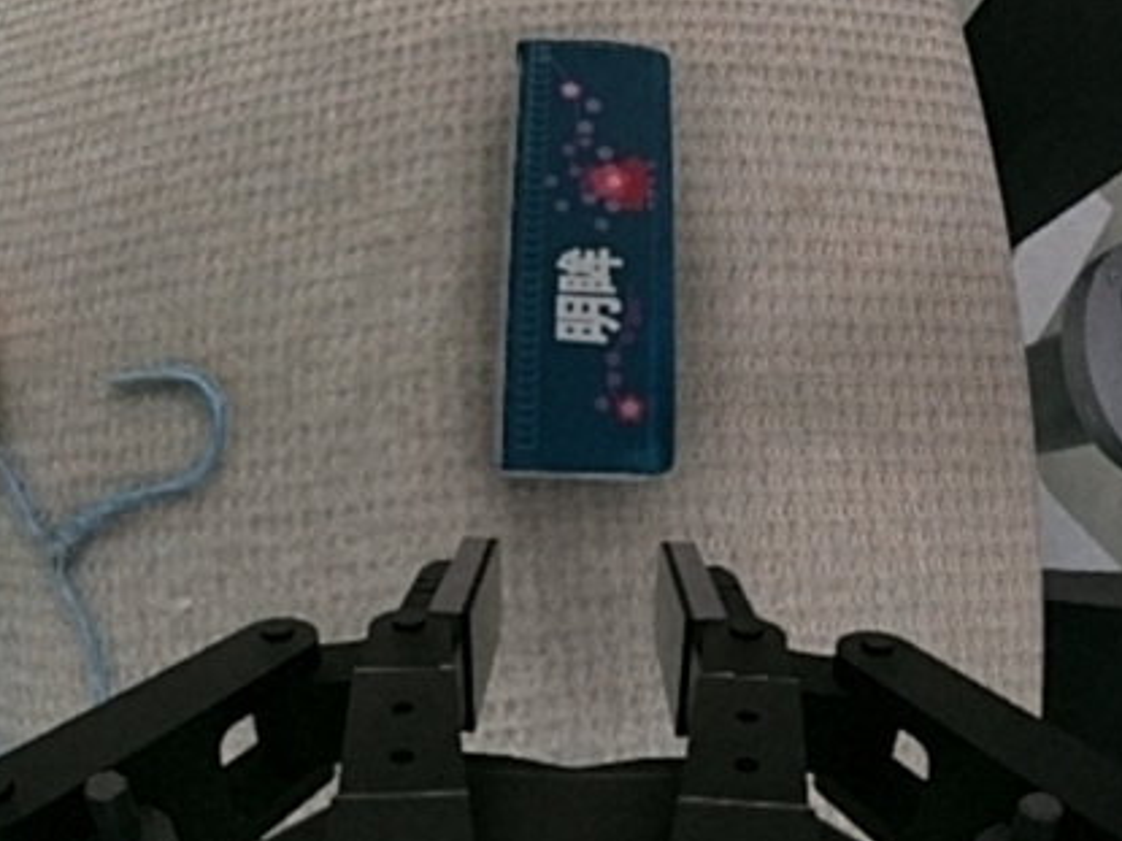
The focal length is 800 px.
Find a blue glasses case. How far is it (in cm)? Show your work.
Position in the image: (598, 263)
Endpoints: (500, 257), (672, 261)
Size in the image = sqrt((672 - 500)^2 + (261 - 257)^2) = 172 px
Real size ≈ 5.8 cm
Distance from the camera = focal length * real size / size in the image = 800 * 5.8 / 172 = 27.0 cm
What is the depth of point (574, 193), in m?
0.260
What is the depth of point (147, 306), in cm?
28.9
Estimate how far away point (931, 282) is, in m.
0.298
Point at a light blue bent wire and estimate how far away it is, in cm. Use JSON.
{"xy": [125, 377], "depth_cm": 28.0}
